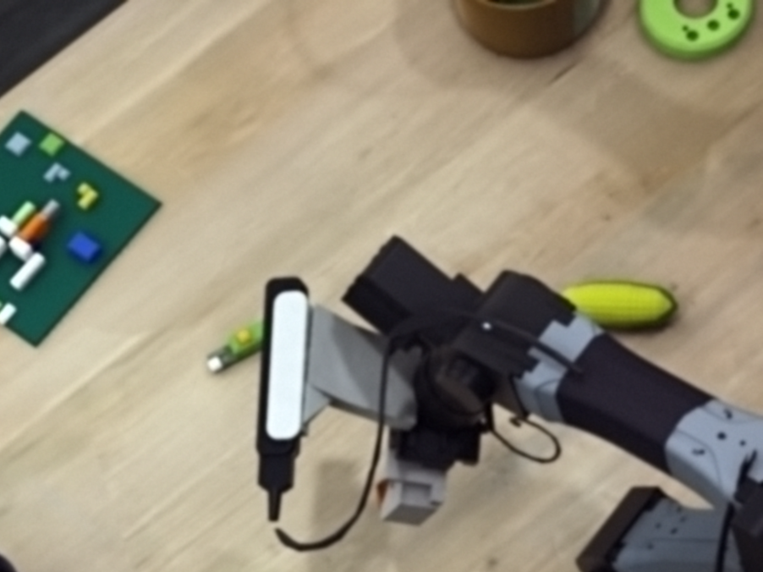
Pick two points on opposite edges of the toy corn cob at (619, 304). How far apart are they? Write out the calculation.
Physical size ≈ 3.5 cm
Edges: (619, 281), (619, 326)
Apparent size = 326 − 281 = 45 px
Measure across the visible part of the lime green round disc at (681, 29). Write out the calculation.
Physical size ≈ 8.4 cm
Edges: (643, 29), (747, 29)
Apparent size = 747 − 643 = 104 px
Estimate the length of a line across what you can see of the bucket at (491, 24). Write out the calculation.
Physical size ≈ 9.9 cm
Edges: (466, 29), (587, 29)
Apparent size = 587 − 466 = 121 px
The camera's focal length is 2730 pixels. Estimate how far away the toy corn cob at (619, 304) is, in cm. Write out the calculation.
Distance from the camera = focal length × physical size ÷ apparent size = 2730 × 3.5 ÷ 45 = 212.3 cm
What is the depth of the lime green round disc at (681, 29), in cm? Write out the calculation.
Distance from the camera = focal length × physical size ÷ apparent size = 2730 × 8.4 ÷ 104 = 220.5 cm
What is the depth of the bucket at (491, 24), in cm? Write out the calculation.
Distance from the camera = focal length × physical size ÷ apparent size = 2730 × 9.9 ÷ 121 = 223.4 cm
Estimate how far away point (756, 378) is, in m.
2.107
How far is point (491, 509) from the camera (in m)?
2.094
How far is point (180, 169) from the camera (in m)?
2.257
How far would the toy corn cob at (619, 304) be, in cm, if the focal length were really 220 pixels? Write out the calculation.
Distance from the camera = focal length × physical size ÷ apparent size = 220 × 3.5 ÷ 45 = 17.1 cm
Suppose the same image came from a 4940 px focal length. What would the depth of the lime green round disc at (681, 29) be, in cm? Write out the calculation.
Distance from the camera = focal length × physical size ÷ apparent size = 4940 × 8.4 ÷ 104 = 399.0 cm
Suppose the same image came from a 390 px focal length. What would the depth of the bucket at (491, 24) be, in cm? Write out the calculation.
Distance from the camera = focal length × physical size ÷ apparent size = 390 × 9.9 ÷ 121 = 31.9 cm
